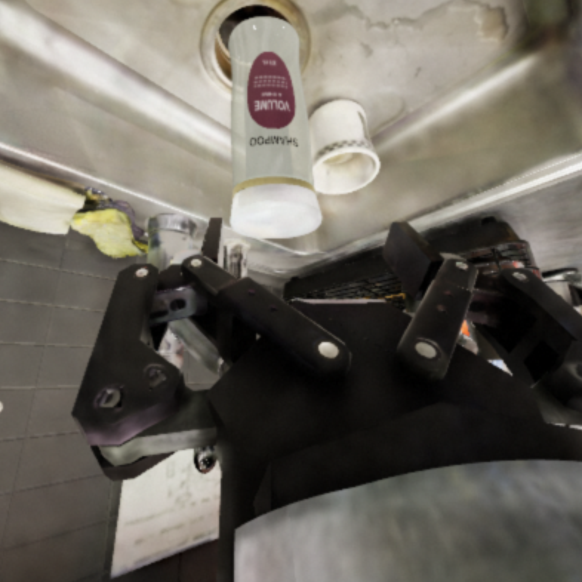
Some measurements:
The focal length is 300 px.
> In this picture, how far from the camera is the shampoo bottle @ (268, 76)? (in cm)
23.6 cm
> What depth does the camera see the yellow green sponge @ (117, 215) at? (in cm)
30.0 cm
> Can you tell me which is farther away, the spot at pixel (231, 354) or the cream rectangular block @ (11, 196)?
the cream rectangular block @ (11, 196)
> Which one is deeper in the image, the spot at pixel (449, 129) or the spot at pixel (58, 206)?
the spot at pixel (449, 129)
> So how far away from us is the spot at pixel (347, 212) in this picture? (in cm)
48.3 cm
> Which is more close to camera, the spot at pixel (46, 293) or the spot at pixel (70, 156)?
the spot at pixel (70, 156)
